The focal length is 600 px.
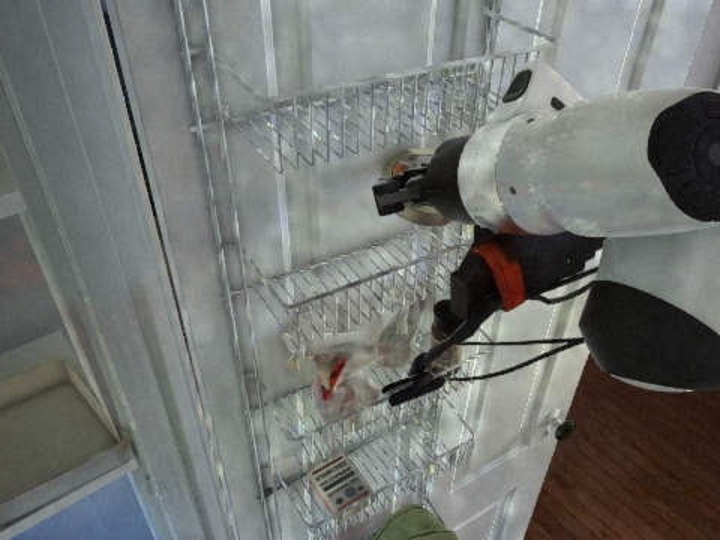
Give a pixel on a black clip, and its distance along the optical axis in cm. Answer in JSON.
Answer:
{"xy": [419, 383], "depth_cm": 69.9}

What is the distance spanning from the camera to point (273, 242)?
25.36 inches

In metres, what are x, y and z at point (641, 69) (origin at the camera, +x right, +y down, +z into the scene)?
(0.386, -0.275, 0.804)

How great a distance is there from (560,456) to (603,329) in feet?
6.52

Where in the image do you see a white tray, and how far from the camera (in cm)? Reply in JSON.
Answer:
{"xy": [41, 459], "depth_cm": 77.0}

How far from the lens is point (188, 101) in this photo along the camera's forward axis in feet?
1.69

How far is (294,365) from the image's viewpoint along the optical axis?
0.67 meters

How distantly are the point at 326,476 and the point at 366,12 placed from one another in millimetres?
635

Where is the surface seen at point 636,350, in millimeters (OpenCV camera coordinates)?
(175, 51, 371)

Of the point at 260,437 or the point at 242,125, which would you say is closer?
the point at 242,125

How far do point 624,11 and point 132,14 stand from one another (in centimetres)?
57.8

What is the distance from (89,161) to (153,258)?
0.16 metres

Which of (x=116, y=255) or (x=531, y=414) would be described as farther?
(x=531, y=414)

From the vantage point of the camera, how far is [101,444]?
0.79 m

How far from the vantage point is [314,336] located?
2.342 feet

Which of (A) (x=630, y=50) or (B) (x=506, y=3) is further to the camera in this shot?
(A) (x=630, y=50)

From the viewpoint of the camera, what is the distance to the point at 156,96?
50.0 cm

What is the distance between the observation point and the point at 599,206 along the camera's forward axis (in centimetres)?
33.4

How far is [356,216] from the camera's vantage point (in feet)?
2.26
